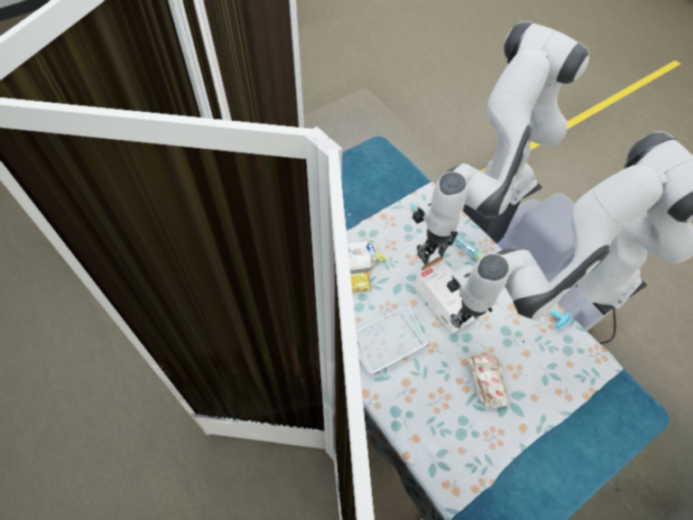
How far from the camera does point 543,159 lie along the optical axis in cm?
300.4

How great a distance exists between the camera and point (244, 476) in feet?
6.675

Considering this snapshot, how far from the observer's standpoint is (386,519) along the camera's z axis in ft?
6.437

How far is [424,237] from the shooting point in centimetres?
180.8

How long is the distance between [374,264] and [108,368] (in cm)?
133.5

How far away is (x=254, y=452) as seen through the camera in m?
2.083

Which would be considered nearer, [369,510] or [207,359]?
[369,510]

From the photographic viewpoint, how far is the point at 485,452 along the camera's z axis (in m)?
1.419

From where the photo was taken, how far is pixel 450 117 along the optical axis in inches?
125.14

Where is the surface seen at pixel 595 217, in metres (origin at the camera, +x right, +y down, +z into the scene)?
(0.545, -0.094, 1.126)

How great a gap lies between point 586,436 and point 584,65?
3.291 feet

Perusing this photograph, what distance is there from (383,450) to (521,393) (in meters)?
0.437

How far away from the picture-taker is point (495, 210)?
1.361 meters

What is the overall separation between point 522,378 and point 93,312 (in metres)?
1.923

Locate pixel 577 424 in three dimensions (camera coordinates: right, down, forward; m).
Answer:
(0.661, 0.470, 1.466)

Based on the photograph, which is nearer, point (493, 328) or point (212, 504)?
point (493, 328)

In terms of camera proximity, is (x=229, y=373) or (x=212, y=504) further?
(x=212, y=504)
